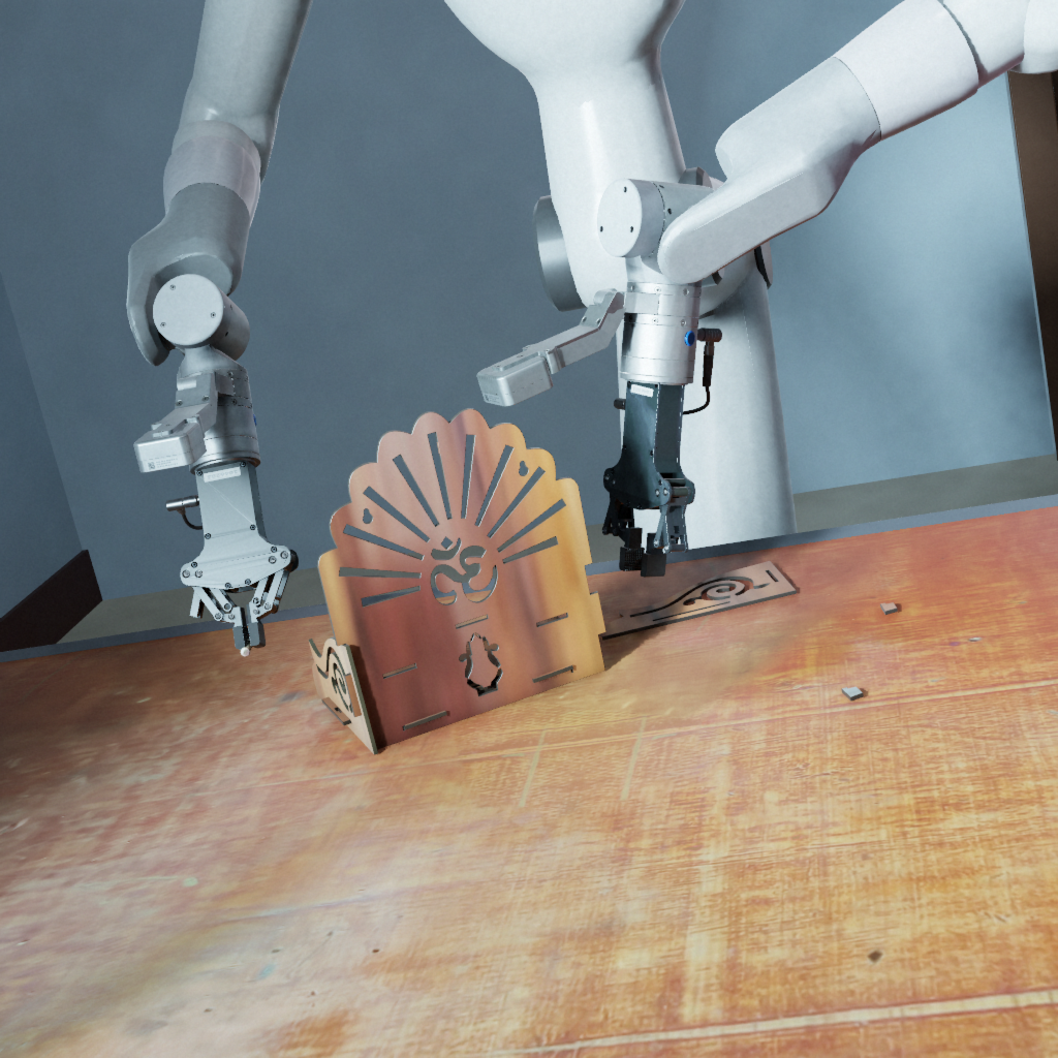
width of the wooden stand - 0.20 m
the wooden stand near <379, 687> → the loose carved side panel near <734, 600> length - 0.31 m
